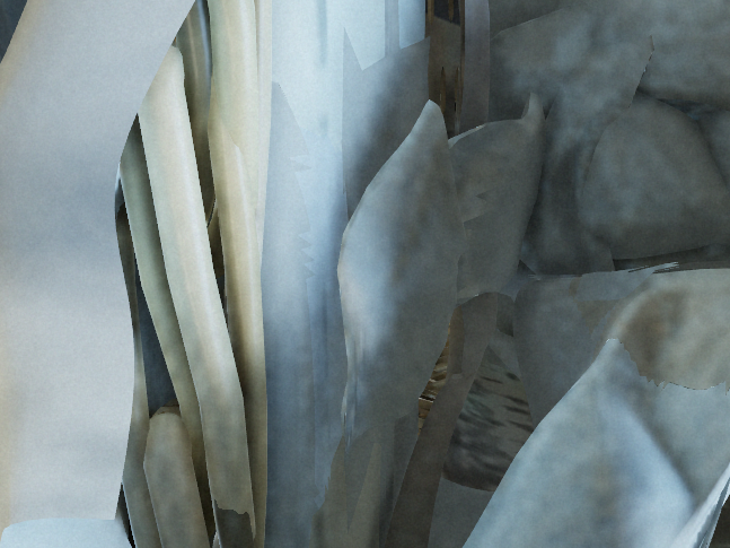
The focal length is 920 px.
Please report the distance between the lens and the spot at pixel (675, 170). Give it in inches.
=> around 11.3 inches
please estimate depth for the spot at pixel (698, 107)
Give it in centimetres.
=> around 28.9 centimetres
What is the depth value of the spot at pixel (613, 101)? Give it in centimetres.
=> around 28.5 centimetres
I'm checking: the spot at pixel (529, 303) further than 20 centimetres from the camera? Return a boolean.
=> true
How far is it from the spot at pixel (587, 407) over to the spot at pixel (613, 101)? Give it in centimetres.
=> around 19.0 centimetres
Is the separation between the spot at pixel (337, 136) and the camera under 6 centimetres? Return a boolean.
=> false
